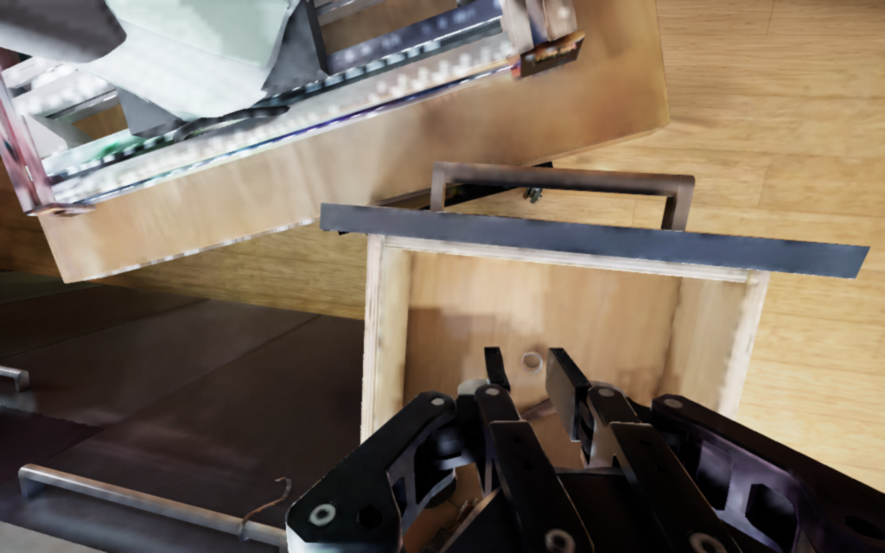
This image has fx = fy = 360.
<question>how far is the hand from the spot at [463, 369] at the finger tips
Give it in centimeters. A rough figure will do.</question>
<answer>21</answer>
<question>What's the left-right and up-down distance between where the gripper is pointing and the spot at [114, 3] in centimeters? A rough figure will do. Use signs: + is left and down.</question>
<answer>[+19, -17]</answer>
<question>whats the distance to the spot at [591, 356] from the gripper fingers
Give it in centimeters. A rough figure will do.</question>
<answer>20</answer>
<question>How much does the wrist need to advance for the fingertips to be even with the spot at [114, 3] in centimeters? A rough figure will do.</question>
<answer>3</answer>
